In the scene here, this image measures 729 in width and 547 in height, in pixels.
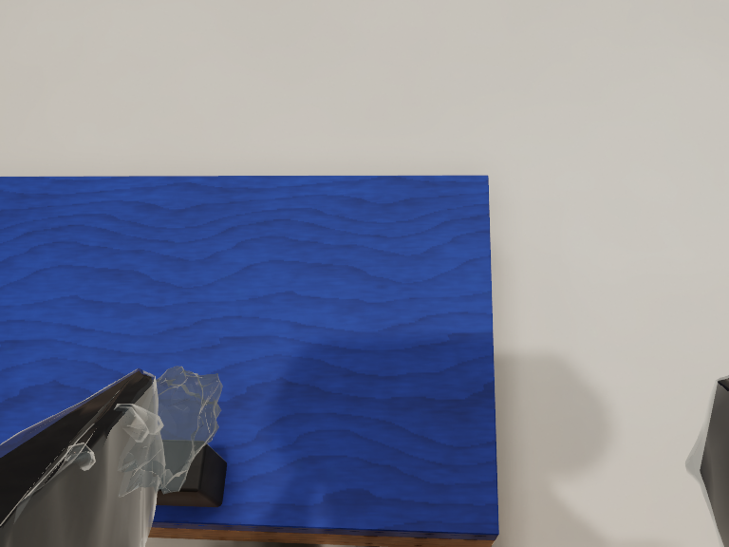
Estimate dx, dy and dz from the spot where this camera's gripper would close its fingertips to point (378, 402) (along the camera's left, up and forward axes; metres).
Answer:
(0.002, -0.018, 0.131)

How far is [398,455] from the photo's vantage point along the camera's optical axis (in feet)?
0.646

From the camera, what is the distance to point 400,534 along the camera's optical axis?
193 millimetres

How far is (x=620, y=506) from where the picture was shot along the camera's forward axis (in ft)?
0.719

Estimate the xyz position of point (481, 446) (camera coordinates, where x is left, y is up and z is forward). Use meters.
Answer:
(-0.030, -0.044, 0.196)

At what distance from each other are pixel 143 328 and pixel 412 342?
0.250 ft

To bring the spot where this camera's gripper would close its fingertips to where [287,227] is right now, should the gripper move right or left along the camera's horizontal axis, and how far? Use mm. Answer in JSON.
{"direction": "left", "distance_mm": 29}

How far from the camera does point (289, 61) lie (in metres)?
0.301

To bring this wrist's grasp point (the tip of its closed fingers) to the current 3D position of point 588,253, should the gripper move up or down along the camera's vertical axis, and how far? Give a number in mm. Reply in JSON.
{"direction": "up", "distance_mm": 22}

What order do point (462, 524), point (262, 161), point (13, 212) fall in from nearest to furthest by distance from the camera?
point (462, 524) → point (13, 212) → point (262, 161)

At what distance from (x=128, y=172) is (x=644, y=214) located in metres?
0.184

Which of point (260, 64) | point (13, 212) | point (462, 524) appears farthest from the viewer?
point (260, 64)

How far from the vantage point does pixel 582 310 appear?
24.6cm

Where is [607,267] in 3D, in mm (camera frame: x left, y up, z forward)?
(-80, 2, 252)

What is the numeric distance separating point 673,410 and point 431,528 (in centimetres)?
8.9

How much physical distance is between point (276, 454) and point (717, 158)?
183 millimetres

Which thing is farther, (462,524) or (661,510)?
(661,510)

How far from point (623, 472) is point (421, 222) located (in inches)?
3.67

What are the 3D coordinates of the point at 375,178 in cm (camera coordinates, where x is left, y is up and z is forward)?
(-0.3, 2.9, 23.5)

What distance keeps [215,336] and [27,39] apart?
18.1 centimetres

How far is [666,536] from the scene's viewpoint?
0.705 feet

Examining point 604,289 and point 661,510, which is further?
point 604,289

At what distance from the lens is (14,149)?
292mm

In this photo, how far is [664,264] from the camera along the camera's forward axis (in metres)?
0.251

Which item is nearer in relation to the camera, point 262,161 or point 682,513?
point 682,513

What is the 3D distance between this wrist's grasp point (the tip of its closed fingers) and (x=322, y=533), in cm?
13.7

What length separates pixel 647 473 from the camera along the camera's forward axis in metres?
0.223
